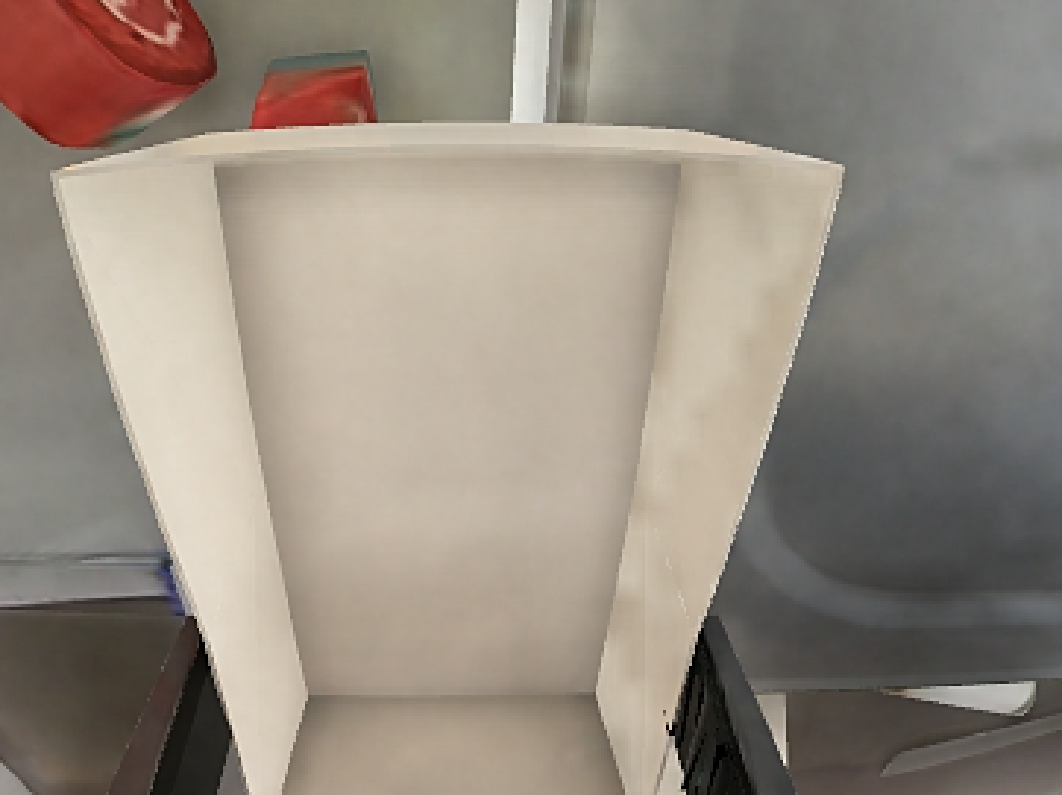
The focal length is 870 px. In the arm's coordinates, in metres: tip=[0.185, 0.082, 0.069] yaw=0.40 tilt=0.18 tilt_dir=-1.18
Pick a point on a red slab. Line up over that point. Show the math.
Red slab: pixel (139, 45)
Spot straight below the gripper: (453, 558)
Error right in the picture: about -0.074 m
Error up in the picture: about 0.081 m
Picture right, in the arm's axes = (cos(yaw), sin(yaw)) = (cos(0.40), sin(0.40)) = (0.921, 0.389)
Picture up, in the arm's axes = (-sin(yaw), cos(yaw)) = (-0.389, 0.921)
Move = error right * picture right + error up * picture up = -0.074 * (0.921, 0.389) + 0.081 * (-0.389, 0.921) = (-0.100, 0.046) m
Target = tip + move = (0.185, 0.082) + (-0.100, 0.046) = (0.085, 0.128) m
Length of the move = sqrt((-0.100)^2 + 0.046^2) = 0.110 m
Lined up to begin with (within 0.02 m)? 0.110 >= 0.02, so no
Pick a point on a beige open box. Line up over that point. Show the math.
Beige open box: pixel (550, 438)
Spot straight below the gripper: (453, 558)
Error right in the picture: about 0.017 m
Error up in the picture: about 0.029 m
Picture right, in the arm's axes = (cos(yaw), sin(yaw)) = (cos(0.40), sin(0.40)) = (0.921, 0.389)
Picture up, in the arm's axes = (-sin(yaw), cos(yaw)) = (-0.389, 0.921)
Move = error right * picture right + error up * picture up = 0.017 * (0.921, 0.389) + 0.029 * (-0.389, 0.921) = (0.004, 0.033) m
Target = tip + move = (0.185, 0.082) + (0.004, 0.033) = (0.189, 0.115) m
Length of the move = sqrt(0.004^2 + 0.033^2) = 0.033 m
Lined up to begin with (within 0.02 m)? 0.033 >= 0.02, so no
